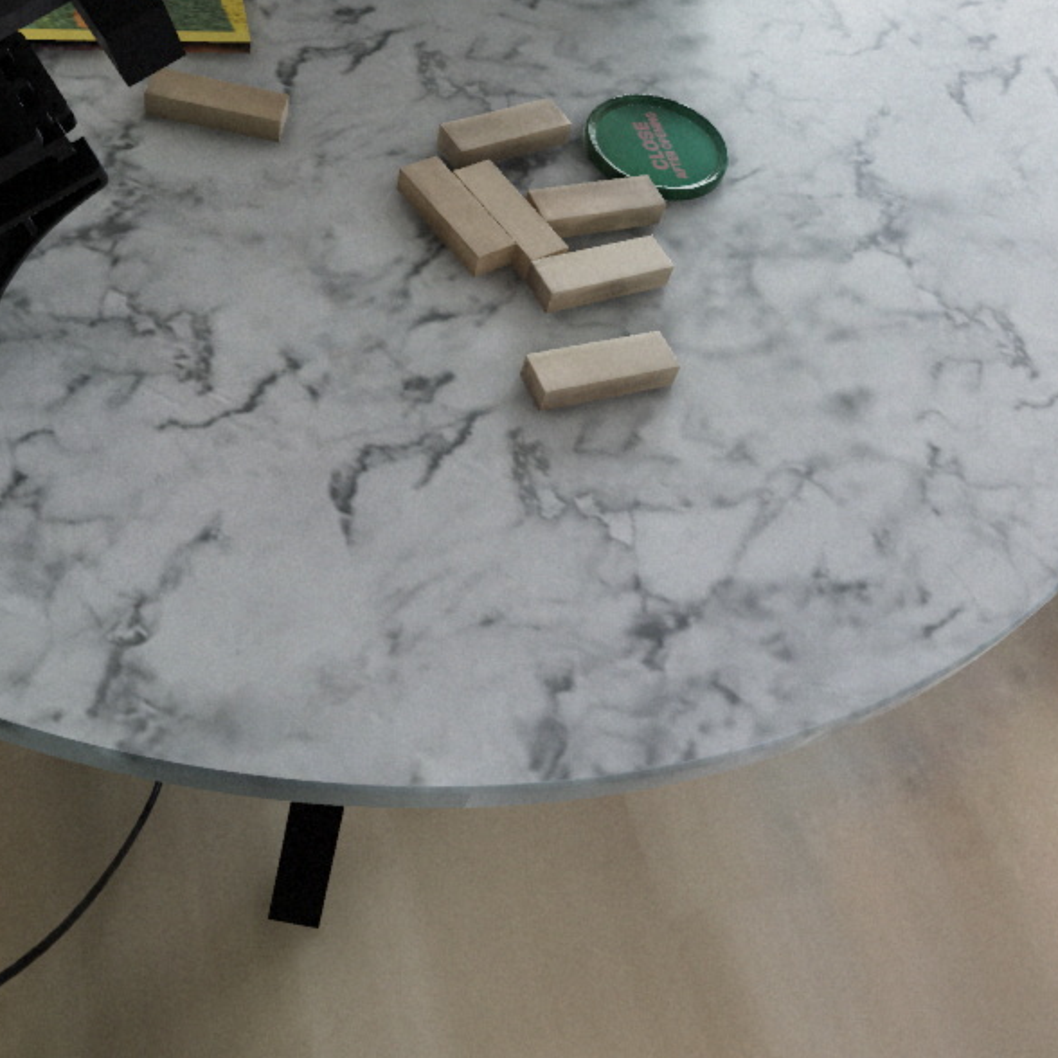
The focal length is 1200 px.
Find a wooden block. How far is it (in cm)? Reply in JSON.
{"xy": [166, 90], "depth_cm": 65.5}
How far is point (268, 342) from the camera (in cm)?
58.4
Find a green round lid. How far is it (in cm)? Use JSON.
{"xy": [627, 137], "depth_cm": 70.8}
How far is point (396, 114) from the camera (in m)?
0.70
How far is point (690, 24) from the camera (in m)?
0.79
